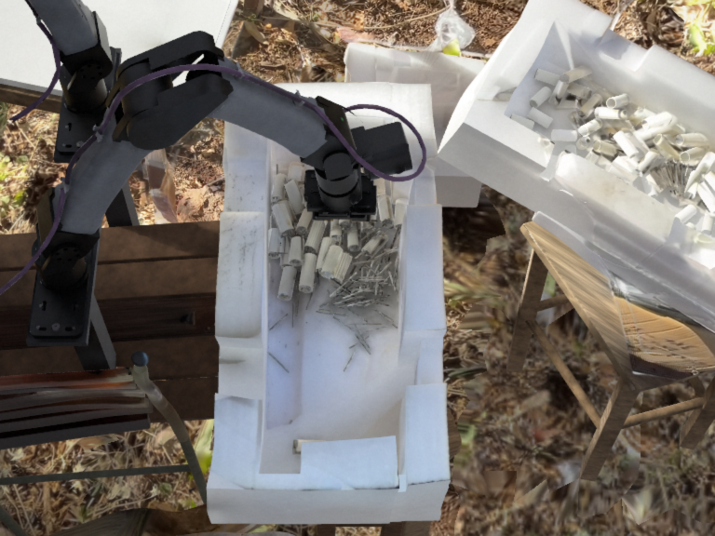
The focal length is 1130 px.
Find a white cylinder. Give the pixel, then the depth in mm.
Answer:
[334, 261], 1640 mm

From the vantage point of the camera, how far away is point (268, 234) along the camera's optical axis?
169.4 centimetres

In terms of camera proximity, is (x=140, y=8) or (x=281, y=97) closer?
(x=281, y=97)

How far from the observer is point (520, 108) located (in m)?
2.125

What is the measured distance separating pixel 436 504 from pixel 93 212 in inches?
22.67

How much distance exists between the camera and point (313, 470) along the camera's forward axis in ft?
4.552

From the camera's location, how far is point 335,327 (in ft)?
5.343

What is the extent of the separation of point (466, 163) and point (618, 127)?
1.004 ft

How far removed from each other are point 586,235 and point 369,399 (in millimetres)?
662

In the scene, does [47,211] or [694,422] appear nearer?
[47,211]

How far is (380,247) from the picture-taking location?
168.1 cm

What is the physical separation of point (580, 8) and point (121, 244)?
0.929 metres

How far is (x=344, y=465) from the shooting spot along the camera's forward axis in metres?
1.390

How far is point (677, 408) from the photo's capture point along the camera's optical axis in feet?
7.701

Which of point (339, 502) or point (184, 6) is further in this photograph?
point (184, 6)

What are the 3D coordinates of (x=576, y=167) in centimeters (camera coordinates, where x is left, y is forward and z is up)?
(-37.8, 194.8, 17.2)

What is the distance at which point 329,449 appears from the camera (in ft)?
4.596

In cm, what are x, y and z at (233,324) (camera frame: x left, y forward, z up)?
(16.4, 149.2, -7.4)
